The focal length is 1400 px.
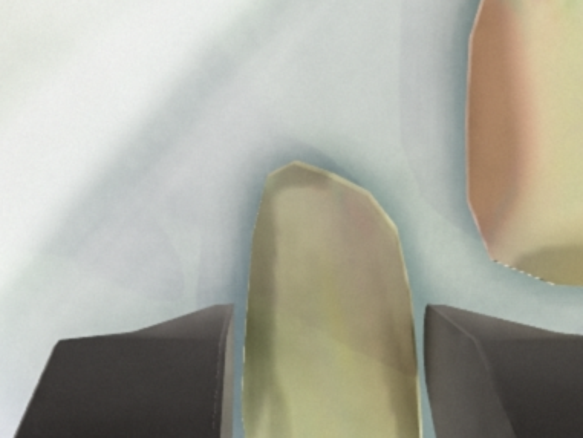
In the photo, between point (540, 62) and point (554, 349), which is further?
point (540, 62)

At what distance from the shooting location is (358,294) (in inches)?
5.34

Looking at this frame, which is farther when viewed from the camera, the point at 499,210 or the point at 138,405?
the point at 499,210

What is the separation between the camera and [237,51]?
0.142m

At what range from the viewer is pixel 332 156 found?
14.1cm

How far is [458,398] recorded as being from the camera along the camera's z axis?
0.112 metres

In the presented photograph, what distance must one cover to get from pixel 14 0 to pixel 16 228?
0.025 meters

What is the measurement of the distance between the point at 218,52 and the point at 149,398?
5.8 cm

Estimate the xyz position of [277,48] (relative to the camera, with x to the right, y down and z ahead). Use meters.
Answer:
(-0.001, -0.017, 0.141)

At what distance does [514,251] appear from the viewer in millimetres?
134

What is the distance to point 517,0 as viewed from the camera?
0.429ft

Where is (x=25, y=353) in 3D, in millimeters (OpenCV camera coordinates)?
(-28, 14, 147)

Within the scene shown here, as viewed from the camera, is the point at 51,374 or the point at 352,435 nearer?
the point at 51,374

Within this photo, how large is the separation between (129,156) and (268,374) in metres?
0.027

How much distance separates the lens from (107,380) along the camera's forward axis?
0.094 metres

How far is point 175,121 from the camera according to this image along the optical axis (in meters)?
0.143

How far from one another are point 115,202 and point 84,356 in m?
0.047
